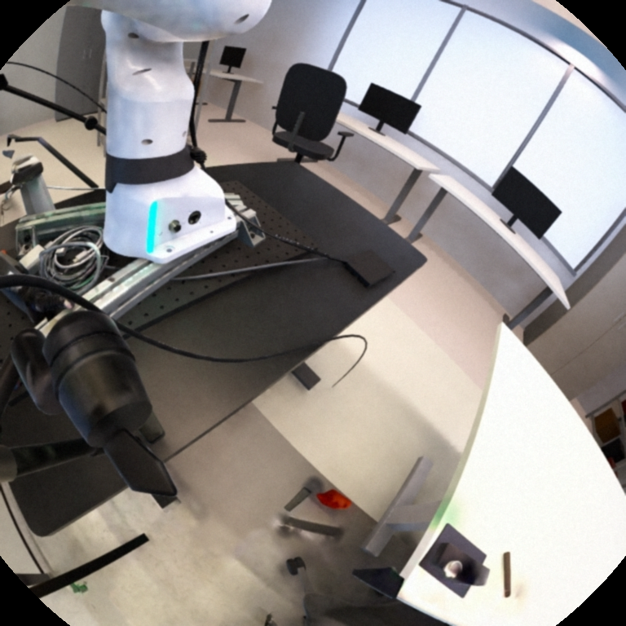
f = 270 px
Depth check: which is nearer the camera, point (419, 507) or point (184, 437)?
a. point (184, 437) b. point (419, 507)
a
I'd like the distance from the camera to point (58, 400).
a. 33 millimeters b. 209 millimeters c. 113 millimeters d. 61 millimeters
d
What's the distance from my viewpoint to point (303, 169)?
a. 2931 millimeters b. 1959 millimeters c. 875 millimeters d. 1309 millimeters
c
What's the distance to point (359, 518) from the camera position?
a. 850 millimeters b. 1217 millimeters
a
